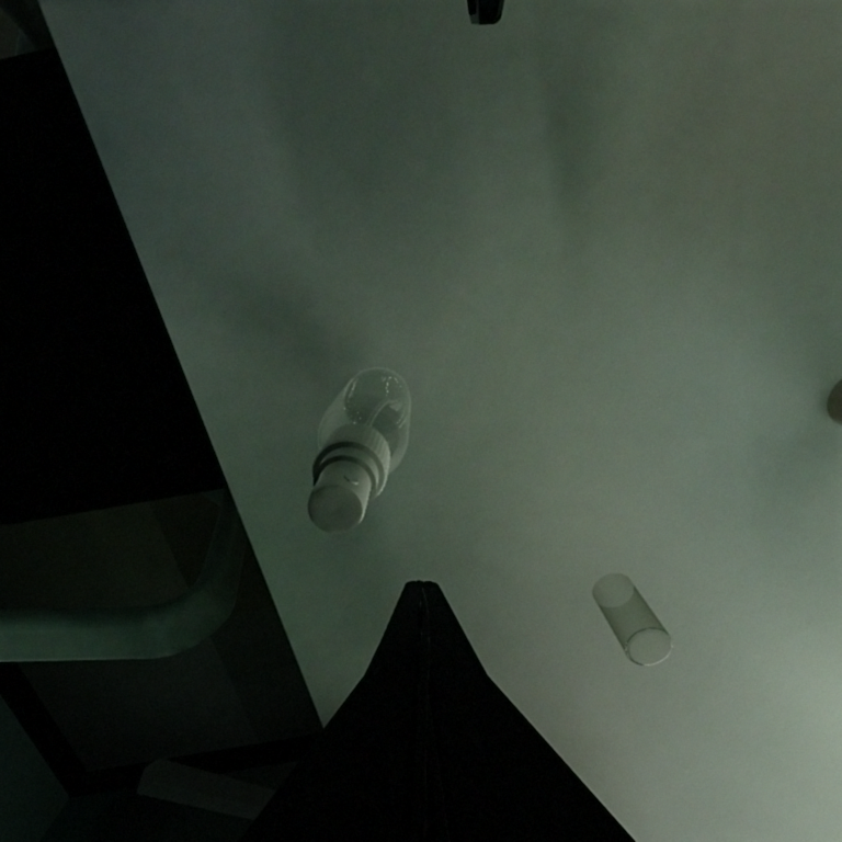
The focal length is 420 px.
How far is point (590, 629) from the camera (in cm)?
25.1
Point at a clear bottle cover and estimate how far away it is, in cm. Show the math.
Pixel: (611, 596)
Edge pixels: (612, 631), (649, 607)
Size in the image = √((649 − 612)² + (631 − 607)²) = 44 px
True size ≈ 2.3 cm
Depth = focal length × true size / size in the image = 420 × 2.3 / 44 = 22.0 cm
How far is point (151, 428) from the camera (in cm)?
48.5
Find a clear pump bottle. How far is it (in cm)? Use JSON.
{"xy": [372, 444], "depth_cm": 12.0}
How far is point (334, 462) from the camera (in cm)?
11.3
